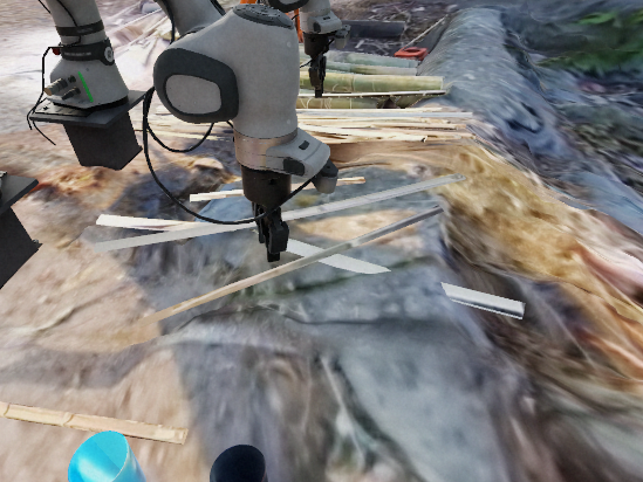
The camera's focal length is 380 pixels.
Euclidean the pale strip located at (473, 297)–the blue cup located at (122, 473): 0.581 m
the single bamboo strip located at (296, 212) camera distance: 0.859 m
camera range gap the pale strip located at (473, 297) over the blue cup located at (122, 473): 0.242 m
closest between the split bamboo strip located at (84, 424) and pixel (269, 108): pixel (269, 108)
est. distance pixel (455, 297) to the split bamboo strip located at (84, 424): 0.640 m
